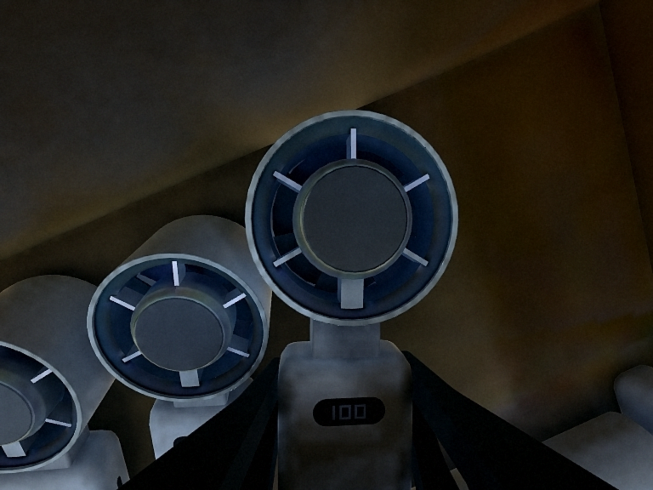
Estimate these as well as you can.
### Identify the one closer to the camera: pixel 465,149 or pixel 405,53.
pixel 405,53

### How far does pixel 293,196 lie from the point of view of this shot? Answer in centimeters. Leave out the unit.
10.9

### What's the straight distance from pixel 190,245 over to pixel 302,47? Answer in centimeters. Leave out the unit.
7.3

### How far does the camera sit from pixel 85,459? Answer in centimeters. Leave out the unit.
14.6

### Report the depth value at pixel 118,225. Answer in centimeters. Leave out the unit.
15.8

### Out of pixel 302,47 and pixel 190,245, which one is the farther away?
pixel 190,245

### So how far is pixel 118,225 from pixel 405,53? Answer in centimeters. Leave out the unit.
13.3

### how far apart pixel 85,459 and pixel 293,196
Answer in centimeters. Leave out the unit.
13.8

